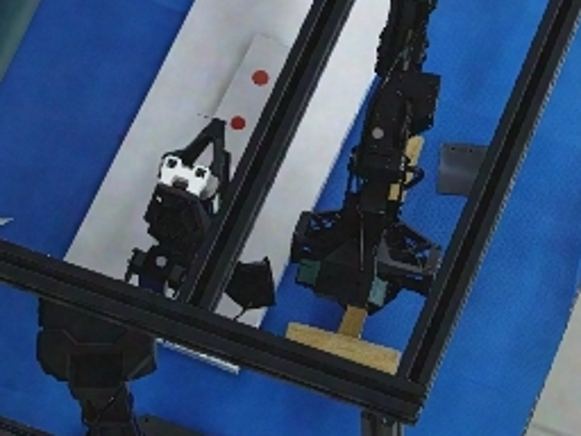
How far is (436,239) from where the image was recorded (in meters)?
2.38

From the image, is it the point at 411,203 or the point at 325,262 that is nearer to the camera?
the point at 325,262

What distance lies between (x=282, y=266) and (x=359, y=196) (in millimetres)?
259

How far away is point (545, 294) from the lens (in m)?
2.35

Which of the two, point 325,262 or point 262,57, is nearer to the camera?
point 325,262

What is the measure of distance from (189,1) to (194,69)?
0.319ft

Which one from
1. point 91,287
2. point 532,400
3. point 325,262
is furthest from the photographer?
point 532,400

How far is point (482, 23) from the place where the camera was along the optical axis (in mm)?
2484

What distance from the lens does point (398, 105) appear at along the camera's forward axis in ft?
7.04

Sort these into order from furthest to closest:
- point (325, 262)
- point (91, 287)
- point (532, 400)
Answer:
point (532, 400) > point (325, 262) > point (91, 287)

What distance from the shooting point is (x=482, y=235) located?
49.79 inches

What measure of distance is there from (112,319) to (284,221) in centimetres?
111.5

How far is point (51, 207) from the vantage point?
2412 mm

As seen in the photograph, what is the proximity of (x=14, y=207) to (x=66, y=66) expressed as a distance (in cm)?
18.0

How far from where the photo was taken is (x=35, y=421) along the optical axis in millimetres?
2306

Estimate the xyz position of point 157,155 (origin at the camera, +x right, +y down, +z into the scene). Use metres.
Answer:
(-0.145, -0.068, 2.416)

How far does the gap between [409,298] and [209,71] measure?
34.7cm

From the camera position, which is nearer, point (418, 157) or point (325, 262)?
point (325, 262)

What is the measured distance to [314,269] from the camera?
2130 millimetres

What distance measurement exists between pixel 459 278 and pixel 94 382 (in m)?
0.65

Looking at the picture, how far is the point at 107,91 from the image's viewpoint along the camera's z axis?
2.47m

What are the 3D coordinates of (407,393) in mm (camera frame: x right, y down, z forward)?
(66, 99, 1232)

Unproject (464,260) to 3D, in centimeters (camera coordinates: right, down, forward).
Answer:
(10.0, 2.4, 126.5)
